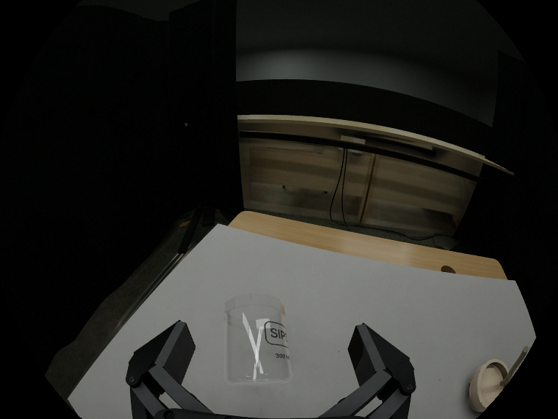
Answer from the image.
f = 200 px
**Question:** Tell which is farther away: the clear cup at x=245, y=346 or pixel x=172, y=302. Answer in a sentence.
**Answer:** That would be pixel x=172, y=302.

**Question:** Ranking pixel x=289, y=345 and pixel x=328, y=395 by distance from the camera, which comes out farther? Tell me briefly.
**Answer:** pixel x=289, y=345

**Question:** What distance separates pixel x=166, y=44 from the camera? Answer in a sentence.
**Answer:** The camera is 91.7 cm from pixel x=166, y=44.

